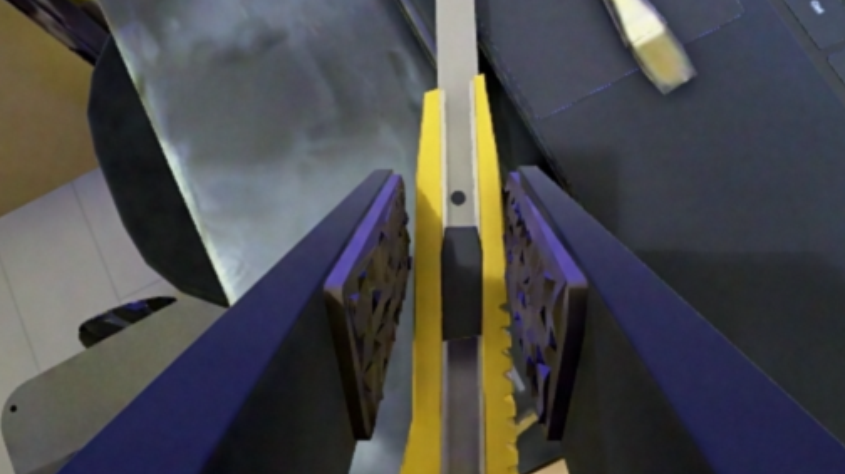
What three-part shift, in the hand's frame, reaches the paintbrush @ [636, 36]? Use a full sentence. Answer: Seen from the gripper's frame, the fingertips reach the paintbrush by moving 5.8 cm right, 4.2 cm up and 5.7 cm forward.
